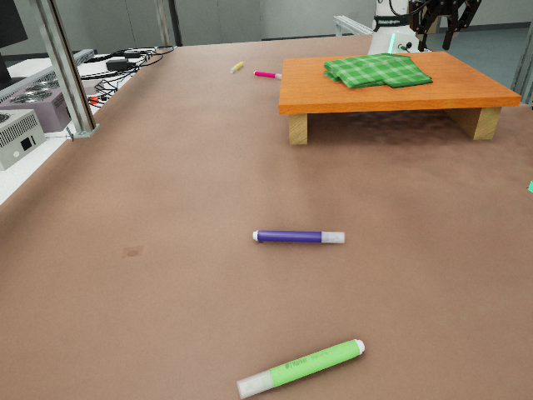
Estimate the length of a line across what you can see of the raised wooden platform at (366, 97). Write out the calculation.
Real size ≈ 48.3 cm
Endpoints: (278, 100), (517, 93)
Size in the image = √((517 - 278)² + (100 - 93)²) = 239 px
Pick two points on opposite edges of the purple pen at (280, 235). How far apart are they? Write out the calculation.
Real size ≈ 10.0 cm
Endpoints: (253, 235), (321, 237)
Size in the image = √((321 - 253)² + (237 - 235)²) = 68 px
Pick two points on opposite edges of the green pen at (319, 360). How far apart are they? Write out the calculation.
Real size ≈ 10.0 cm
Endpoints: (272, 378), (363, 344)
Size in the image = √((363 - 272)² + (378 - 344)²) = 97 px
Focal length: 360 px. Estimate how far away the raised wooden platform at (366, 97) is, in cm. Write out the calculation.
Depth = focal length × real size / size in the image = 360 × 48.3 / 239 = 72.8 cm
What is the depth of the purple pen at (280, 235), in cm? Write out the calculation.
Depth = focal length × real size / size in the image = 360 × 10.0 / 68 = 52.9 cm
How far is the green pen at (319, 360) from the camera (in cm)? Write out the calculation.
Depth = focal length × real size / size in the image = 360 × 10.0 / 97 = 37.1 cm
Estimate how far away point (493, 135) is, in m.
0.804
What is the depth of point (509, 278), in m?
0.453
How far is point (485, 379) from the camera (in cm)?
34.7
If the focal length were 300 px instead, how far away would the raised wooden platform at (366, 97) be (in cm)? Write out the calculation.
Depth = focal length × real size / size in the image = 300 × 48.3 / 239 = 60.6 cm
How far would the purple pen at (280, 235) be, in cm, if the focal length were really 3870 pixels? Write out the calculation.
Depth = focal length × real size / size in the image = 3870 × 10.0 / 68 = 569.1 cm
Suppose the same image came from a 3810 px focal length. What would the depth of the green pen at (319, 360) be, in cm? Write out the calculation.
Depth = focal length × real size / size in the image = 3810 × 10.0 / 97 = 392.8 cm
